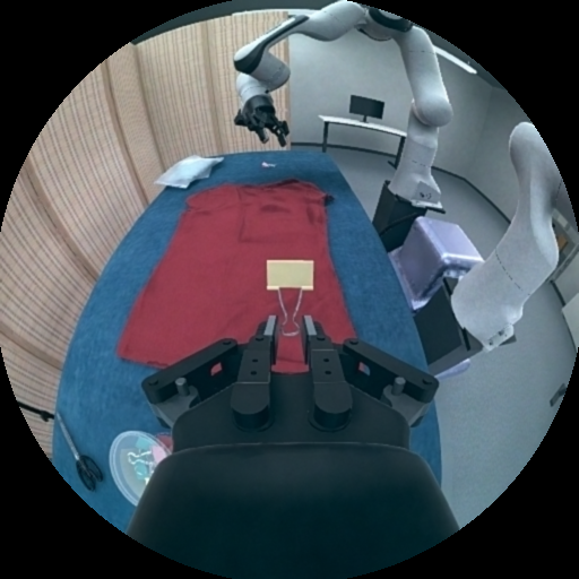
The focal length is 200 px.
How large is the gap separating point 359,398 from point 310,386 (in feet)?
0.066

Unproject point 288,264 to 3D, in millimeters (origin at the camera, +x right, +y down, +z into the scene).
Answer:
(0, -17, 138)

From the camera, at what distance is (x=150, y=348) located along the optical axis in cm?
26.4

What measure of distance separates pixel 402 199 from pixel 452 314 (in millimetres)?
427

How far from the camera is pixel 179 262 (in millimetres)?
376

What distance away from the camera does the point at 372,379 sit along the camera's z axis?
88mm

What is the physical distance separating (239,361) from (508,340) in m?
0.539

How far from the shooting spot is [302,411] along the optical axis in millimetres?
61

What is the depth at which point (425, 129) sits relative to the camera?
399 millimetres

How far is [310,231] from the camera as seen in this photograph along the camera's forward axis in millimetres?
430

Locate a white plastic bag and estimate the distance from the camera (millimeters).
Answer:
(195, 165), 635 millimeters

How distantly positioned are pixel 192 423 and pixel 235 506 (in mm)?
48

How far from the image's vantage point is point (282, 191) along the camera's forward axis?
52.8cm

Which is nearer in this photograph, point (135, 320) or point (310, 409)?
point (310, 409)

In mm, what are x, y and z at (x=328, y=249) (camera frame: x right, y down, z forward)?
(78, -81, 398)

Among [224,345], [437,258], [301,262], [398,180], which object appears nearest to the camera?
[224,345]

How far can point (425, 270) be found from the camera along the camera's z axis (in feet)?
1.583

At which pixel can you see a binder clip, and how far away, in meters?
(294, 278), 0.141 meters
